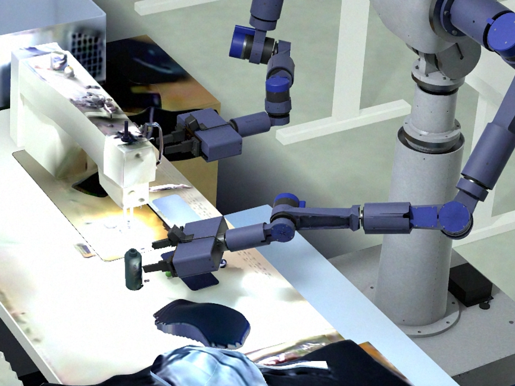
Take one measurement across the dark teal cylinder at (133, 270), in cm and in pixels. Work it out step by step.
Actual size ≈ 9.1 cm
Edges: (132, 248), (134, 290)
Size in pixels = sqrt((134 - 132)^2 + (290 - 248)^2) = 42 px
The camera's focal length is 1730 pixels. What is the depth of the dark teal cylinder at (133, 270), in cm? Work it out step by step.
Distance from the camera = focal length * actual size / size in pixels = 1730 * 9.1 / 42 = 374.8 cm
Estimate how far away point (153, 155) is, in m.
3.649
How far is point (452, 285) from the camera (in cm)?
440.0
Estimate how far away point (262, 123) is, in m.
3.840
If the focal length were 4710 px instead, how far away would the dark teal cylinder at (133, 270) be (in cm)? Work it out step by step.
Distance from the camera = focal length * actual size / size in pixels = 4710 * 9.1 / 42 = 1020.5 cm
